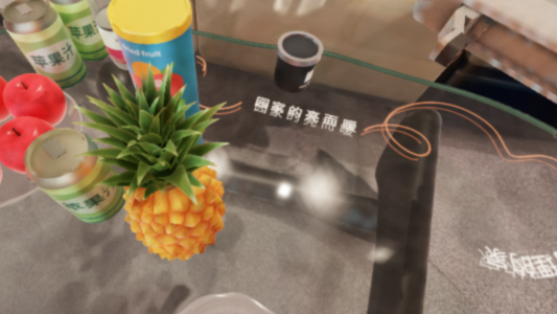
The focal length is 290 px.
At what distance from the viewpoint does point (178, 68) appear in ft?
0.850

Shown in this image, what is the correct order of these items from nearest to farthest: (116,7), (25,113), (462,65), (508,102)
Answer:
(116,7) → (25,113) → (462,65) → (508,102)

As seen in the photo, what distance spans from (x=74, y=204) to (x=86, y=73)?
0.877 feet

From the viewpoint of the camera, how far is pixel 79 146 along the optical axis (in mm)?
249

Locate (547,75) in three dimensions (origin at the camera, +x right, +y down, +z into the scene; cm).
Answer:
(18.9, -5.8, 24.5)

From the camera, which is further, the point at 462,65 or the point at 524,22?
the point at 462,65

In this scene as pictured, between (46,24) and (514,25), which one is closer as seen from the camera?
(514,25)

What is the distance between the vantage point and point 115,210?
12.44 inches

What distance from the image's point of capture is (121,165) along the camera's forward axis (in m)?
0.184

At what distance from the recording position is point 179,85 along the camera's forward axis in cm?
27.5

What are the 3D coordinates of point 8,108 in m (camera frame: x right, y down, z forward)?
(-0.343, -0.061, 0.313)

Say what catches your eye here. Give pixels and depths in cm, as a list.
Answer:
- green can [61, 64]: 37.3 cm
- pineapple [158, 169]: 19.1 cm
- small black cup [303, 50]: 44.5 cm

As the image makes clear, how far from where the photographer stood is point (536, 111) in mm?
981

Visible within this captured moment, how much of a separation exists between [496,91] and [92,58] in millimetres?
1027

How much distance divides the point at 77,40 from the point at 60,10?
0.047 metres

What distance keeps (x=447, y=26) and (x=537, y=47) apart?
2.34 inches

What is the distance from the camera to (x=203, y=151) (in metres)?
0.207

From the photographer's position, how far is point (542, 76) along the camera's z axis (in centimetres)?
24.7
